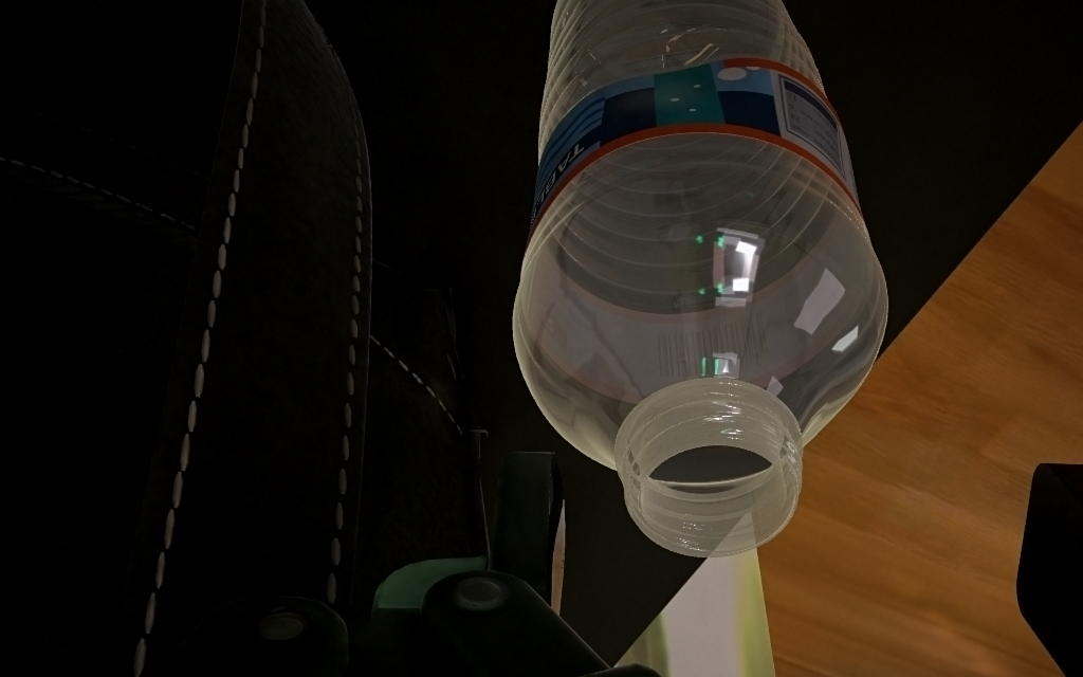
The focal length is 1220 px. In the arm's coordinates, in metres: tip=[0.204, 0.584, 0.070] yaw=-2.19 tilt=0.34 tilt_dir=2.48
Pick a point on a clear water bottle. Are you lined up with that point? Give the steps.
Clear water bottle: at (719, 277)
Going straight down, the gripper lands at: (770, 455)
Error right in the image ~ -0.006 m
Error up in the image ~ 0.013 m
Image right, in the arm's axes = (cos(yaw), sin(yaw)) = (cos(-2.19), sin(-2.19)) = (-0.580, -0.814)
Image up, in the arm's axes = (-sin(yaw), cos(yaw)) = (0.814, -0.580)
Move = error right * image right + error up * image up = -0.006 * (-0.580, -0.814) + 0.013 * (0.814, -0.580) = (0.014, -0.003) m
Target = tip + move = (0.204, 0.584) + (0.014, -0.003) = (0.218, 0.581) m
Distance to move = sqrt(0.014**2 + (-0.003)**2) = 0.014 m
Lined up (within 0.02 m)? 0.014 < 0.02, so yes
